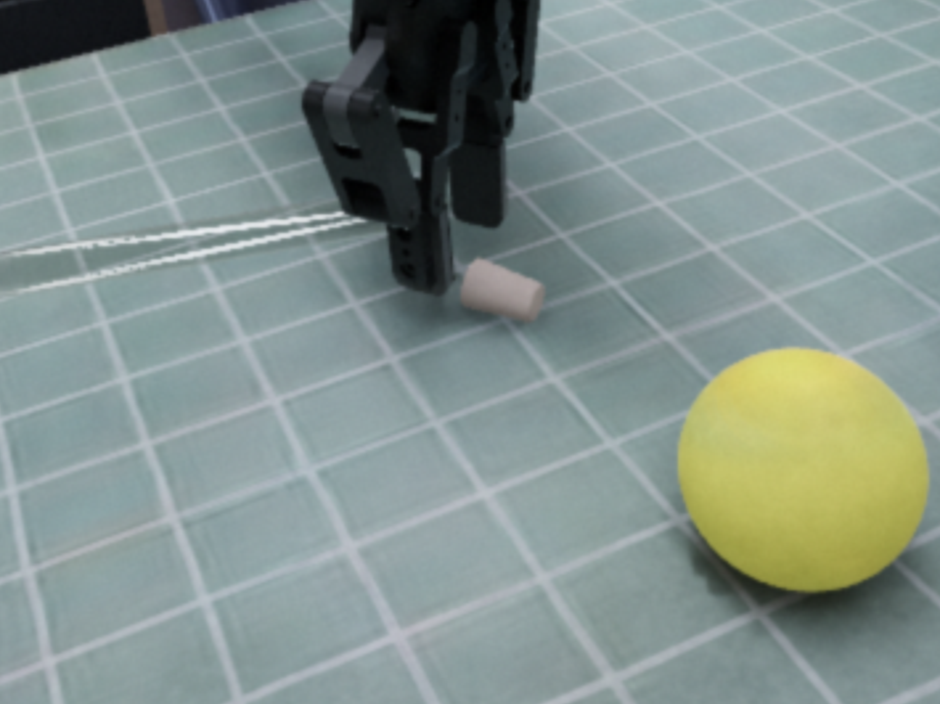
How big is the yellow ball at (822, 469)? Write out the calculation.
Physical span ≈ 6.5 cm
Endpoints: (677, 469), (929, 469)
Apparent span = 929 − 677 = 252 px
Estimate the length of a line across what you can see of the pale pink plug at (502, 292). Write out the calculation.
Physical span ≈ 3.1 cm
Endpoints: (463, 279), (542, 305)
Apparent span = √((542 − 463)² + (305 − 279)²) = 83 px
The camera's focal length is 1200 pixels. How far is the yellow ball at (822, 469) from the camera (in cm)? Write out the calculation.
Depth = focal length × physical span / apparent span = 1200 × 6.5 / 252 = 31.0 cm
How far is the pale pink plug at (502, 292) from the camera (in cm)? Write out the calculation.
Depth = focal length × physical span / apparent span = 1200 × 3.1 / 83 = 44.8 cm
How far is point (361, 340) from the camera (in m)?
0.454
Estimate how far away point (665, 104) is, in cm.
58.6
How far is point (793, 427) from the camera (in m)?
0.309
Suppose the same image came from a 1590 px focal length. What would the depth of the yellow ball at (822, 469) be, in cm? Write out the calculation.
Depth = focal length × physical span / apparent span = 1590 × 6.5 / 252 = 41.0 cm
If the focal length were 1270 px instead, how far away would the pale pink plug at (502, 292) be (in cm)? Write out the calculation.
Depth = focal length × physical span / apparent span = 1270 × 3.1 / 83 = 47.4 cm
